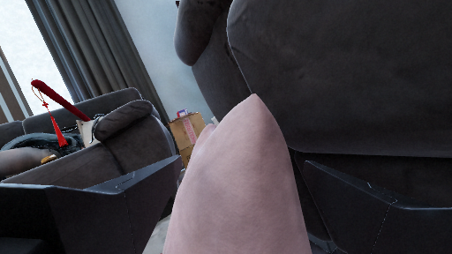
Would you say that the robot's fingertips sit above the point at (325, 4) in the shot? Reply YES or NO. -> NO.
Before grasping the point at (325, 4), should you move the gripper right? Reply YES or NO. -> YES
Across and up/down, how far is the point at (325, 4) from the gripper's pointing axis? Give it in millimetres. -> Shift 48 mm to the right and 102 mm up.
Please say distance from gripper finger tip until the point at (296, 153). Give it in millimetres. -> 136 mm from the fingertips.
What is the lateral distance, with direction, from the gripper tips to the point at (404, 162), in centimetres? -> Around 12.2 cm to the right.
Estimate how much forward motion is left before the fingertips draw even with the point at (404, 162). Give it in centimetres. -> Estimated 0.9 cm.
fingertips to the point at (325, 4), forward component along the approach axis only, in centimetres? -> Approx. 1.2 cm.
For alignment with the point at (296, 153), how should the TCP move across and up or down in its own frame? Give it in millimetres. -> The sideways and vertical offset from the gripper's axis to the point at (296, 153) is 84 mm to the right and 37 mm down.
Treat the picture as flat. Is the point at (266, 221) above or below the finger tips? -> In the picture, the point at (266, 221) is below the finger tips.
